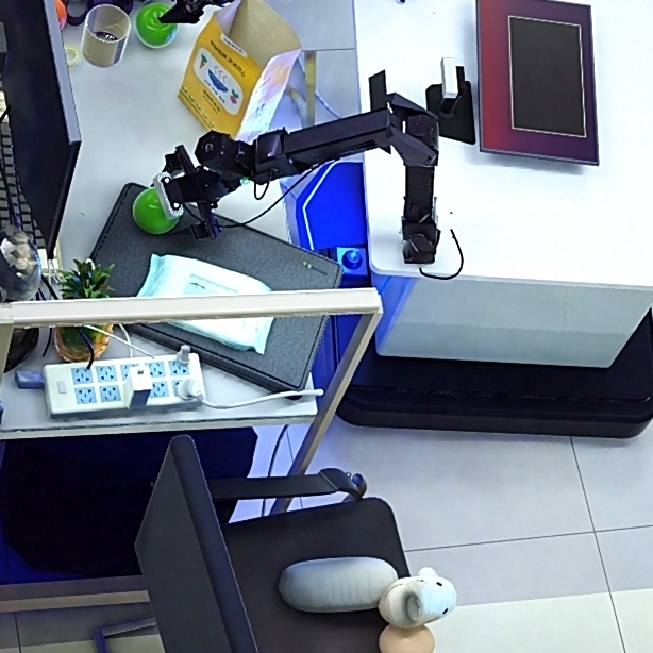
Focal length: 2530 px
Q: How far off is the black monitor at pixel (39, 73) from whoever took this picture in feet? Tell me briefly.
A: Roughly 13.0 ft from the viewpoint.
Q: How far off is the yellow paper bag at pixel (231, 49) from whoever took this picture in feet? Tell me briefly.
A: Roughly 14.1 ft from the viewpoint.
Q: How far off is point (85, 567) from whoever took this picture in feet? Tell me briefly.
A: Roughly 15.8 ft from the viewpoint.
